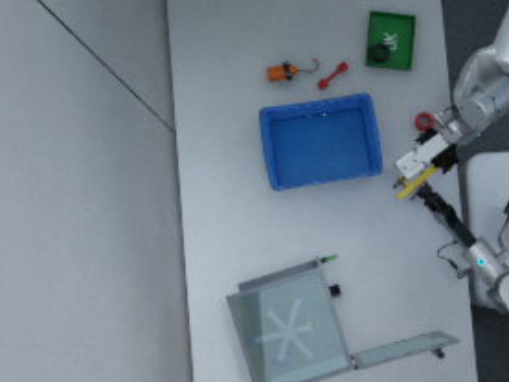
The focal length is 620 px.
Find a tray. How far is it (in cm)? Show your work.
Location: (395, 26)
Edges: (387, 68), (393, 13)
Span in pixels = √((393 - 387)² + (68 - 13)²) = 55 px
Actual span ≈ 12.9 cm
Distance from the camera = focal length × actual span / span in pixels = 620 × 12.9 / 55 = 145.4 cm
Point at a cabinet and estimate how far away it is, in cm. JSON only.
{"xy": [313, 346], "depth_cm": 110.6}
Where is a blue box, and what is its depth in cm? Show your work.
Location: (296, 151)
Edges: (262, 150), (378, 133)
Span in pixels = √((378 - 262)² + (150 - 133)²) = 117 px
Actual span ≈ 24.8 cm
Distance from the camera = focal length × actual span / span in pixels = 620 × 24.8 / 117 = 131.4 cm
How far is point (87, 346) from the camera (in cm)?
77.9
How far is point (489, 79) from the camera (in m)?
1.03
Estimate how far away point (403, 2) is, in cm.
141.3
